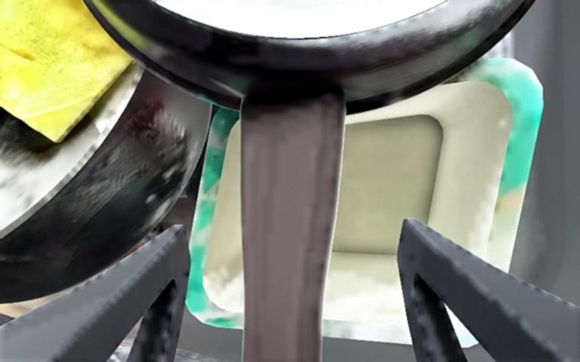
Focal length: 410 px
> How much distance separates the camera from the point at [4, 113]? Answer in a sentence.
The depth is 25.5 centimeters.
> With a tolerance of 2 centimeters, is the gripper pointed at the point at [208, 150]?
nope
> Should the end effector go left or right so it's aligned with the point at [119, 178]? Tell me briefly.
Easy: left.
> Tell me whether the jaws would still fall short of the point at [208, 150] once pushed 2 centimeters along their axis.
yep
